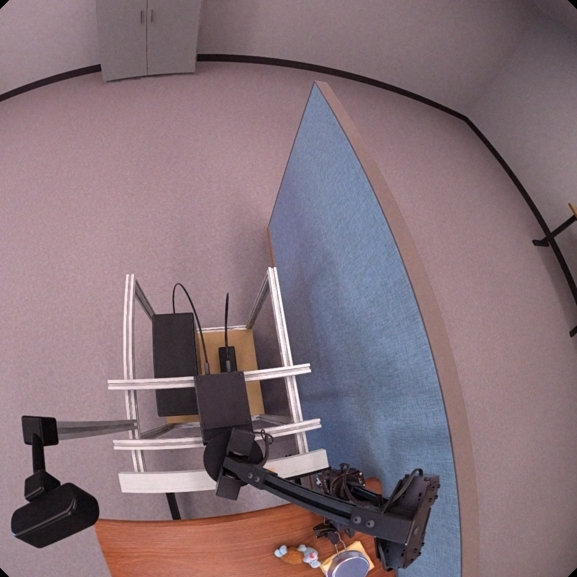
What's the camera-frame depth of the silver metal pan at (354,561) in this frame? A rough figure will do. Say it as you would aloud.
thirty-seven centimetres
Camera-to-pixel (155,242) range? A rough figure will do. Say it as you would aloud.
one hundred twenty-nine centimetres
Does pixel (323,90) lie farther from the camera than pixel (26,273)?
no
